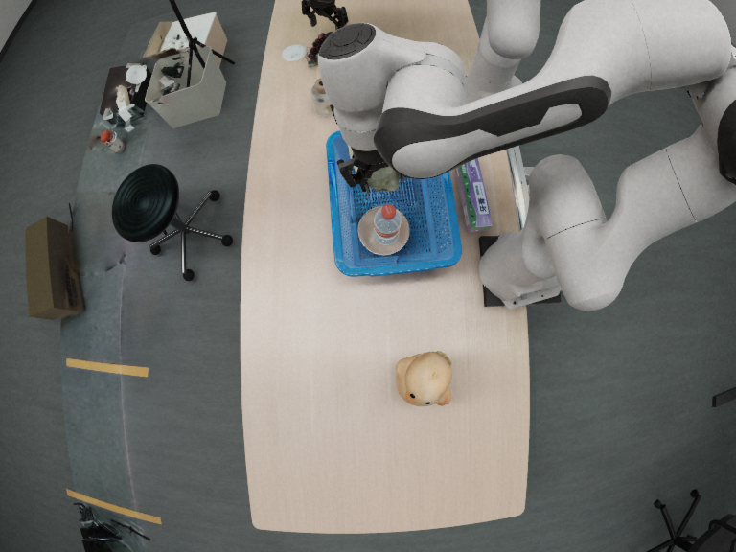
Q: Give your best guess for how wide the plush duck is.
[A] 37.0 centimeters
[B] 10.0 centimeters
[C] 19.2 centimeters
[D] 5.2 centimeters
A: [B] 10.0 centimeters
Q: What is the depth value of the bottle @ column 388, row 237?
[A] 31.4 centimeters
[B] 49.6 centimeters
[C] 78.5 centimeters
A: [C] 78.5 centimeters
Q: Work out how far the plush duck is from the camera's viewpoint.
[A] 30.4 centimeters
[B] 61.5 centimeters
A: [B] 61.5 centimeters
